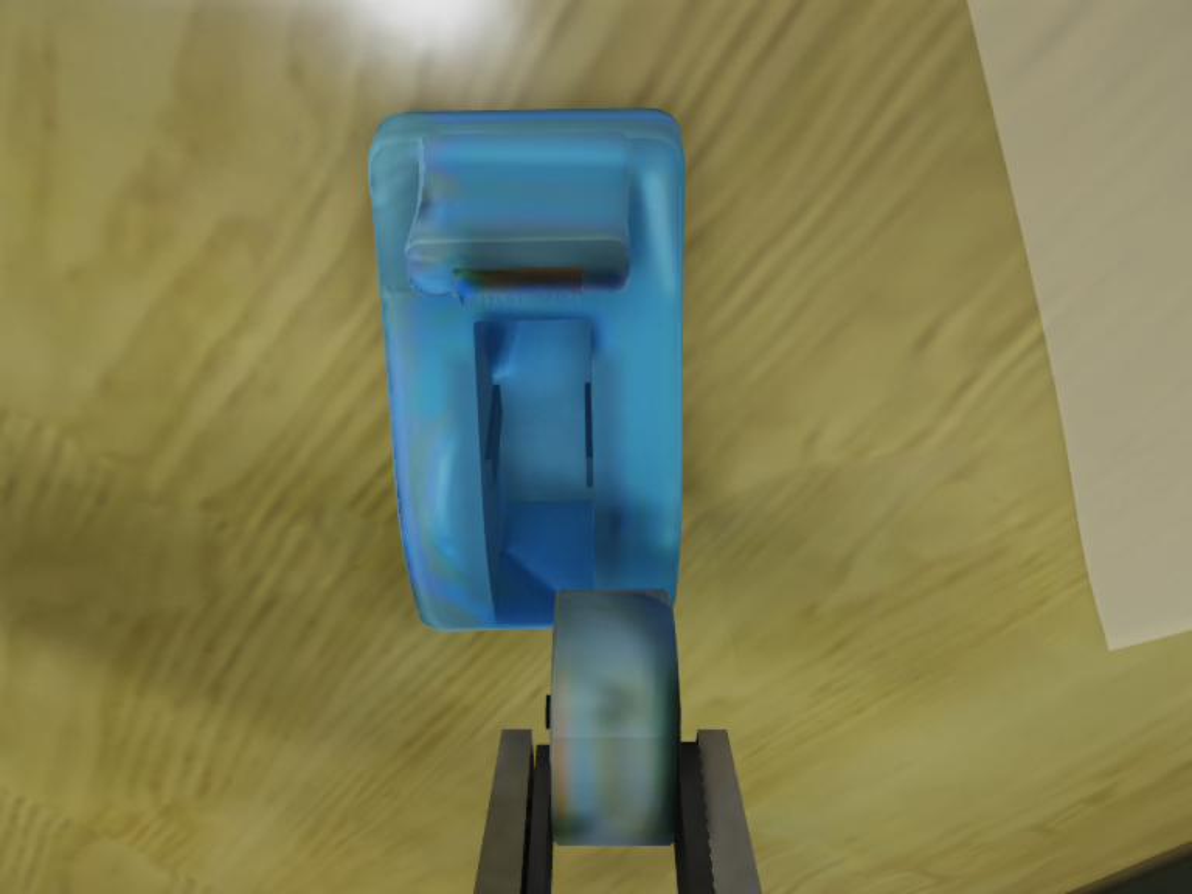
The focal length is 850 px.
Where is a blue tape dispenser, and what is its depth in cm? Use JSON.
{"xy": [557, 314], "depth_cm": 14.8}
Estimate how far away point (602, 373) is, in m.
0.151
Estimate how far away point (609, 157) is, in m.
0.135
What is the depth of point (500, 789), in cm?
10.9
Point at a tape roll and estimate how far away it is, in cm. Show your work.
Pixel: (596, 713)
Edge pixels: (613, 588), (613, 845)
Apparent size = 845 − 588 = 257 px
Real size ≈ 3.5 cm
Depth = focal length × real size ÷ apparent size = 850 × 3.5 ÷ 257 = 11.6 cm
